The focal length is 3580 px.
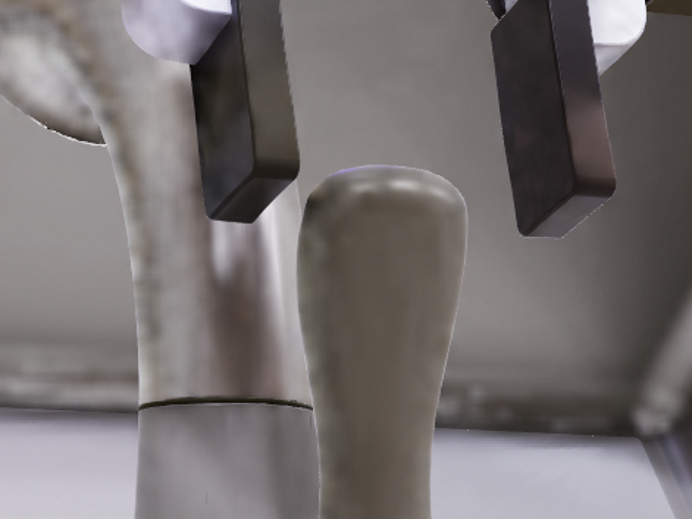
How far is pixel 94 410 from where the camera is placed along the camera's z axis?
3.614ft

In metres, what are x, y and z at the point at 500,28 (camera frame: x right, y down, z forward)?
(0.025, -0.037, 0.574)

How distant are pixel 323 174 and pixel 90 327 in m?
0.09

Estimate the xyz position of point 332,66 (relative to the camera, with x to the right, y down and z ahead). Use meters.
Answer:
(-0.004, -0.057, 1.057)

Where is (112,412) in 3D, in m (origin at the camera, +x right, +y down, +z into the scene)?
(-0.072, 0.047, 1.104)

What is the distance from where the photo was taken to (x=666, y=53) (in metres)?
1.09

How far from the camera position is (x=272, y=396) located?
1.927ft

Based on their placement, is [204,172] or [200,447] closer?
[204,172]

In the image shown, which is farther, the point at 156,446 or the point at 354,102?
the point at 354,102

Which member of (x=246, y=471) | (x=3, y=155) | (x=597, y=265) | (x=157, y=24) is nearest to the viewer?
(x=157, y=24)

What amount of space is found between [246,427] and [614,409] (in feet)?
1.99

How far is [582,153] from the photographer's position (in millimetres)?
551

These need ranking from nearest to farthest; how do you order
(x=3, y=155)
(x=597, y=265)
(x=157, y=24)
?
(x=157, y=24), (x=3, y=155), (x=597, y=265)

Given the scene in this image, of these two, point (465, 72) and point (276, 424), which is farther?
point (465, 72)

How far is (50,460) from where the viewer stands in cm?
108.0

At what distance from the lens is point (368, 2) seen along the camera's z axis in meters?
1.04

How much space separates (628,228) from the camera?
3.722 ft

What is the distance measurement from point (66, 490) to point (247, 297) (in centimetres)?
49.2

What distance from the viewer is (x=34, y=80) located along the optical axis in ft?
2.17

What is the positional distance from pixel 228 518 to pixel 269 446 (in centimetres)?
1.4

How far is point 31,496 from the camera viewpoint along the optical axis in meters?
1.07

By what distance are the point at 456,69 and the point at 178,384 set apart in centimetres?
49.3

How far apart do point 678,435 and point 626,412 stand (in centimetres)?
1.9
